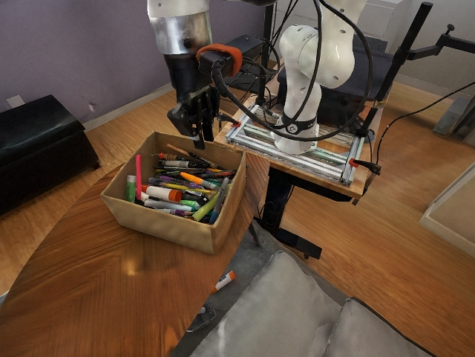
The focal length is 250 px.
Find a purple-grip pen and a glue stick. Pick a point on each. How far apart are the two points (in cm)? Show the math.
Purple-grip pen: at (191, 185), depth ~ 52.8 cm
Glue stick: at (173, 194), depth ~ 53.3 cm
Difference across the image ~ 4.3 cm
Depth difference = 53.3 - 52.8 = 0.5 cm
Straight-line distance = sqrt(difference across the image**2 + depth difference**2) = sqrt(4.3**2 + 0.5**2) = 4.3 cm
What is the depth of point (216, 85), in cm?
31.4
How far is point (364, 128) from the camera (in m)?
1.040
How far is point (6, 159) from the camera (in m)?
1.436
